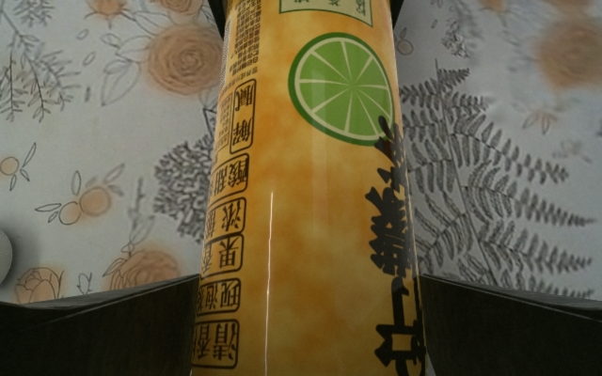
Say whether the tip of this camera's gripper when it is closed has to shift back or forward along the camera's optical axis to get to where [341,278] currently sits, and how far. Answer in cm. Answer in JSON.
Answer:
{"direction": "back", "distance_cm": 3.1}

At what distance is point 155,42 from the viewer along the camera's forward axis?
0.657ft

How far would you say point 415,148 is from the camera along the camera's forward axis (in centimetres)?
18.5

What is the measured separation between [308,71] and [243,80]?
0.020 metres

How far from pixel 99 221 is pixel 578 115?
224 mm

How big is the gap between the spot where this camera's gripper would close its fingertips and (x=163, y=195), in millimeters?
85

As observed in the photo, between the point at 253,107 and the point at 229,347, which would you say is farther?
the point at 253,107

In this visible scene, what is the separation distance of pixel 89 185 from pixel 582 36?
0.828 ft

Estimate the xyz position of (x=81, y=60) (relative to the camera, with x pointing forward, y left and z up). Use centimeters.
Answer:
(19.5, 10.6, 6.2)

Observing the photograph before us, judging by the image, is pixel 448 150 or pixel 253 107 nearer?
pixel 253 107

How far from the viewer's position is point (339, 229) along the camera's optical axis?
92mm

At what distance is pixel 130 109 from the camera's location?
187 millimetres

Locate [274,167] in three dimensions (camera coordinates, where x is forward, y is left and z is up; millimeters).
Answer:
(99, 7, 5)

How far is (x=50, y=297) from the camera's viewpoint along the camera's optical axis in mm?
158

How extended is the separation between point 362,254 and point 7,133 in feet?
0.575

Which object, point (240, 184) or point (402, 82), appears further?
point (402, 82)

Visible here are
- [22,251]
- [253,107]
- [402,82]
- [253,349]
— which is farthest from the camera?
[402,82]

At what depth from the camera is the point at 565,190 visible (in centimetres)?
18.0

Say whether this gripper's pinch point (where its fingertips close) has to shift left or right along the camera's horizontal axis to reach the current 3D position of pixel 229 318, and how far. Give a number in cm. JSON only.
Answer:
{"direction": "left", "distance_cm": 1.8}

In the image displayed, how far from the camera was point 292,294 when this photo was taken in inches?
3.39

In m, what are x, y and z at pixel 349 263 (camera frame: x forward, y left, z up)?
(0.090, -0.011, -0.017)

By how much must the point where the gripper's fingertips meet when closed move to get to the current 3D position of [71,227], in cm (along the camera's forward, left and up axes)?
(4.9, 9.8, 0.7)

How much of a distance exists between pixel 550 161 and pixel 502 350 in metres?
0.143

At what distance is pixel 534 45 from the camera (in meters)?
0.207

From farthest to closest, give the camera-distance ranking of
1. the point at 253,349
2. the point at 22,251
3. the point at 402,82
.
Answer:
the point at 402,82 → the point at 22,251 → the point at 253,349

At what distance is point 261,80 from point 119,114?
105mm

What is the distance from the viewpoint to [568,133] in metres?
0.190
